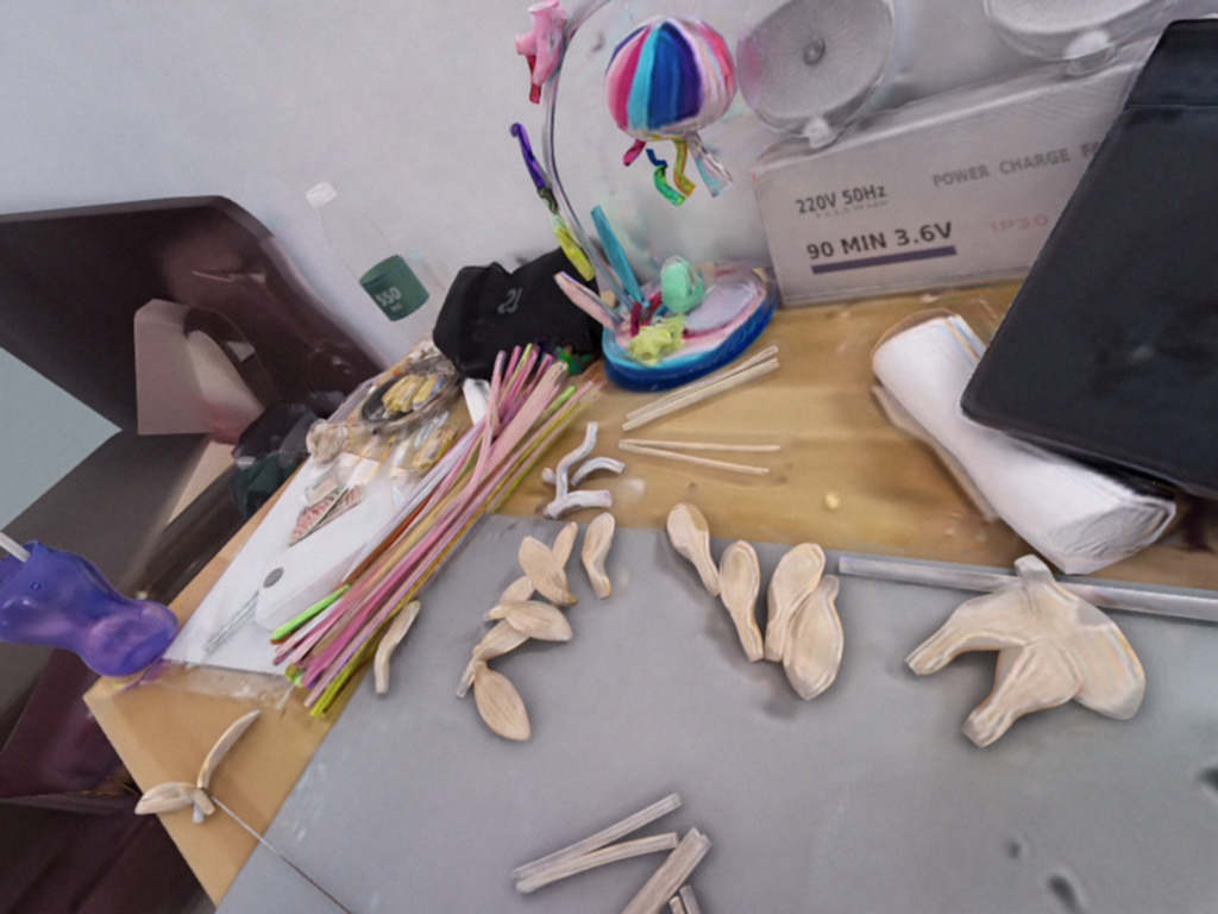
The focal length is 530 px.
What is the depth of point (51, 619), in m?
0.46
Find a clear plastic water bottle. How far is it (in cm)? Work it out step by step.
Position in the image: (368, 244)
Endpoints: (361, 286), (400, 254)
Size in the image = √((400 − 361)² + (286 − 254)²) = 50 px
Actual size ≈ 6.4 cm
Distance = focal length × actual size ÷ size in the image = 530 × 6.4 ÷ 50 = 67.8 cm
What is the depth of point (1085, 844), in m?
0.18
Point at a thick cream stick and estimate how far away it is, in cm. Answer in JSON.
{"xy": [651, 414], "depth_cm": 43.3}
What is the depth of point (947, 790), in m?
0.21
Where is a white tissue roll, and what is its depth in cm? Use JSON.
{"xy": [917, 358], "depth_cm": 31.6}
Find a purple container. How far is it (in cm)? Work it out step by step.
Position in the image: (45, 593)
Endpoints: (70, 650), (98, 568)
Size in the image = √((98 − 70)² + (650 − 568)²) = 87 px
Actual size ≈ 7.6 cm
Distance = focal length × actual size ÷ size in the image = 530 × 7.6 ÷ 87 = 46.3 cm
